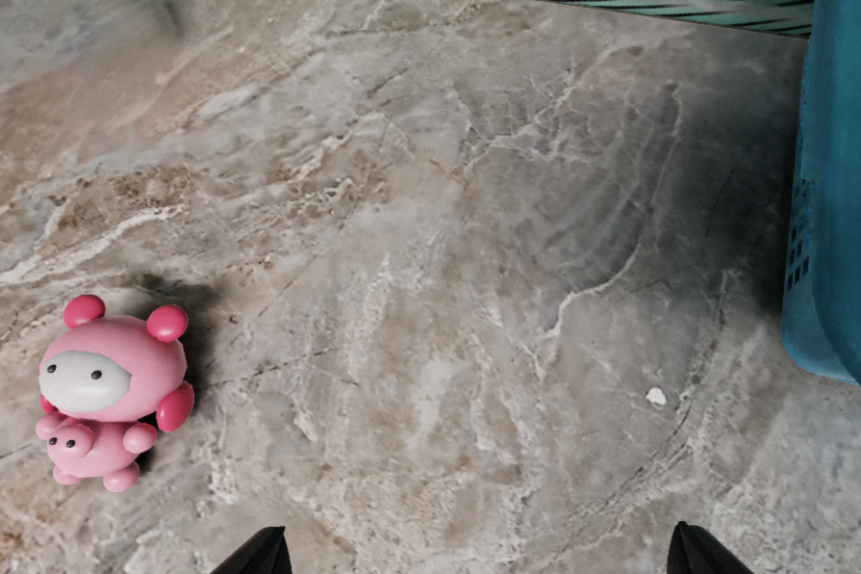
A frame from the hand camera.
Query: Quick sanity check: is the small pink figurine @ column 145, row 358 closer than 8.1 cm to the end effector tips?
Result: nope
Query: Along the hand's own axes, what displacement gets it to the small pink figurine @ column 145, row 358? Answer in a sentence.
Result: Measured from the fingertips in gripper coordinates, the small pink figurine @ column 145, row 358 lies 14.1 cm to the left, 3.9 cm down and 12.3 cm forward.
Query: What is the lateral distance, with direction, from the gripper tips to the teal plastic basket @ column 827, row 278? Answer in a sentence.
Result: The side offset from the fingertips to the teal plastic basket @ column 827, row 278 works out to 10.1 cm to the right.
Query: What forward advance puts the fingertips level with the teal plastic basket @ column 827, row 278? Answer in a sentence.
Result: Only counting the approach direction, the teal plastic basket @ column 827, row 278 is forward of the fingertip plane by 7.8 cm.
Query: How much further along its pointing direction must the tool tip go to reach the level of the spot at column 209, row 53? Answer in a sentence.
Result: Looking down the gripper's axis, the fingertips are behind the spot at column 209, row 53 by 26.9 cm.
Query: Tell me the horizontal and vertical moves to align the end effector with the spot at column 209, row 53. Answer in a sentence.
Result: In its own frame, the gripper should go toward the spot at column 209, row 53 by 17.1 cm to the left and 8.3 cm up.
